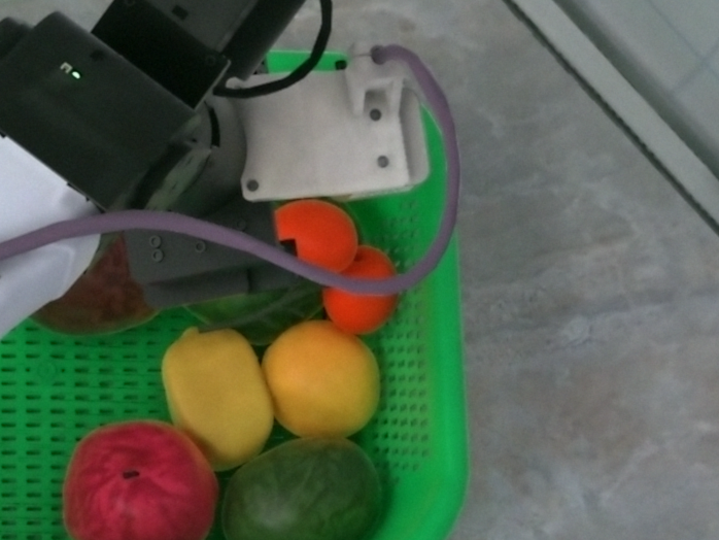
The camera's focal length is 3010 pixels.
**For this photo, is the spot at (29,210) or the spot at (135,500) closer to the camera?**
the spot at (29,210)

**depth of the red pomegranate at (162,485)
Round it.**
1.4m

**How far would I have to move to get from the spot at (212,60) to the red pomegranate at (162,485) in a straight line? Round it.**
0.3m

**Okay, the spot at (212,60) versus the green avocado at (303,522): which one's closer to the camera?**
the spot at (212,60)

